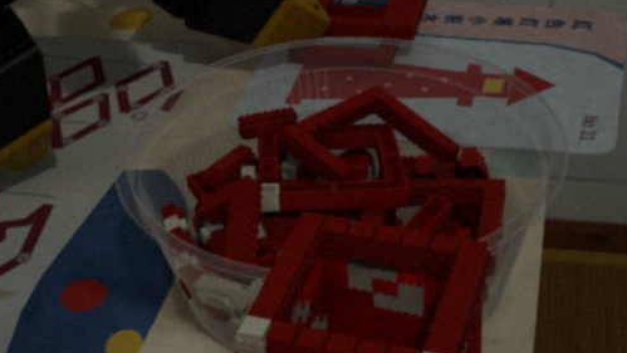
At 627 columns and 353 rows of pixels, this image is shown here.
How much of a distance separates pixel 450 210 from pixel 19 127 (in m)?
0.189

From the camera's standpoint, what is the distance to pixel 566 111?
0.561m

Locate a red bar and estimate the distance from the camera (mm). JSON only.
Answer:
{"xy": [214, 177], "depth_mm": 468}

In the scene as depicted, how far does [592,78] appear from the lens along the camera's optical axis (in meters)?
0.585

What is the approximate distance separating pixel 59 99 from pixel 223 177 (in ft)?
0.549

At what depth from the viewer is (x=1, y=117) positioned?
1.620 feet

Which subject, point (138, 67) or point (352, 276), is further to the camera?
point (138, 67)

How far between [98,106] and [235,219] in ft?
0.629

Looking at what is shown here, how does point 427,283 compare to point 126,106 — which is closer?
point 427,283

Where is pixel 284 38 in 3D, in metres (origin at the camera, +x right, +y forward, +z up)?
(-0.015, 0.591, 0.070)

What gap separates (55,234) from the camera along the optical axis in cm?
50.1

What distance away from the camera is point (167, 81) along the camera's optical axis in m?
0.609

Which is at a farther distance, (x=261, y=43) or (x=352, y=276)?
(x=261, y=43)

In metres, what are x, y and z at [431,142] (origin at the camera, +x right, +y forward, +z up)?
(0.049, 0.487, 0.014)

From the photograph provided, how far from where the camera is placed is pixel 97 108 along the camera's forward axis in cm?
58.9

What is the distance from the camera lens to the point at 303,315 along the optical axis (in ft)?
1.119

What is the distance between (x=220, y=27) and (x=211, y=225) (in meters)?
0.167

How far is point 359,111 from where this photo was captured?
493 mm
